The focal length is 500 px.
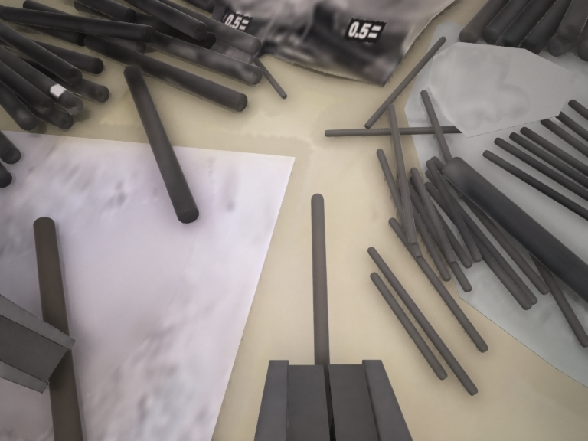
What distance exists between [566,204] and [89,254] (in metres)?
0.226

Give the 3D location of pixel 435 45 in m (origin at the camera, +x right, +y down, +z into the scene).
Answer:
(0.080, -0.100, 0.287)

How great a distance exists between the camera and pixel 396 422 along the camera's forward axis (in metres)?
0.093

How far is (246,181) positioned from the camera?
263 mm

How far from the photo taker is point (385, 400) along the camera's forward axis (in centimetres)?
9.8

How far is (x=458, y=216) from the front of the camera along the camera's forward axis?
0.724 ft

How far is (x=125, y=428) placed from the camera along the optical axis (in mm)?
202

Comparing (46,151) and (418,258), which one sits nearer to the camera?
(418,258)

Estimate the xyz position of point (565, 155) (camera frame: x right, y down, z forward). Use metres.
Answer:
(0.124, -0.029, 0.230)

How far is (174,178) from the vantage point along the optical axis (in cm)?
25.8

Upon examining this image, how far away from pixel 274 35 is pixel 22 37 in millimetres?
180

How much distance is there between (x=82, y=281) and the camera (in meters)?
0.248

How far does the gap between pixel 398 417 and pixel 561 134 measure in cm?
19.5

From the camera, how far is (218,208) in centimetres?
25.6

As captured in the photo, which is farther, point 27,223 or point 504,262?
point 27,223

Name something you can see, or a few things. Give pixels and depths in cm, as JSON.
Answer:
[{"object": "thick dark grey rod", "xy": [576, 276], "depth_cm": 18.9}]

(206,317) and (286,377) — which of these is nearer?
(286,377)

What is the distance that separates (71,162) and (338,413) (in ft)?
0.838
